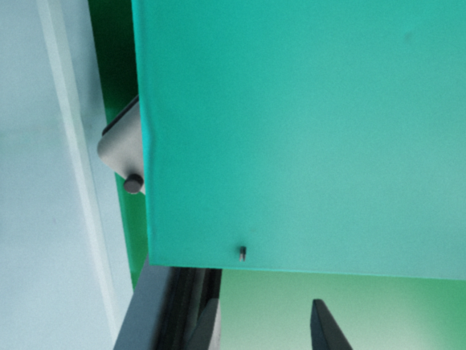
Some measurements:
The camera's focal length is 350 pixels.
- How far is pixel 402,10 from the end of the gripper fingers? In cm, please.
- Approximately 11.7 cm.
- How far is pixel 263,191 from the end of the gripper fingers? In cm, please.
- Approximately 6.0 cm.
